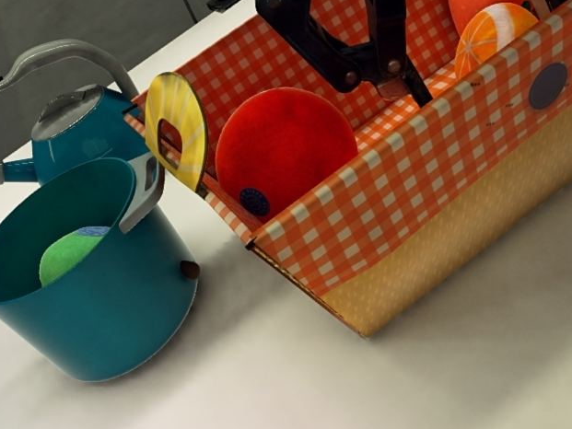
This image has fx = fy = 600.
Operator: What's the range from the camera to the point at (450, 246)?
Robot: 10.8 in.
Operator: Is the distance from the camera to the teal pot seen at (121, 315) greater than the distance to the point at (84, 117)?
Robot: no
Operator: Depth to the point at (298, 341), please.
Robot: The depth is 11.9 in.
